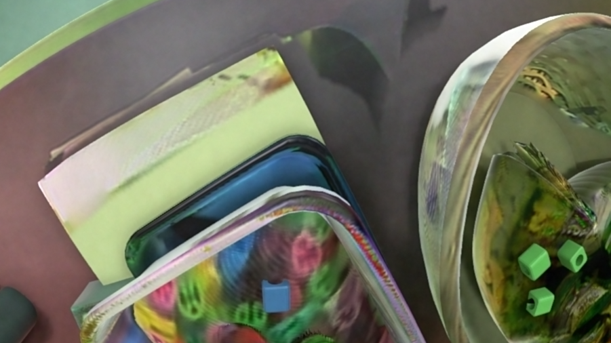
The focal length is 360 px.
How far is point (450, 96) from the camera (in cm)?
12.6
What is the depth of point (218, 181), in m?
0.169
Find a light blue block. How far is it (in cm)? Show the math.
Location: (271, 302)
Edge pixels: (263, 296), (290, 296)
Apparent span = 290 − 263 = 27 px
Real span ≈ 1.1 cm
Distance = focal length × real span ÷ apparent span = 360 × 1.1 ÷ 27 = 14.7 cm
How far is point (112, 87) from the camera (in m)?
0.169
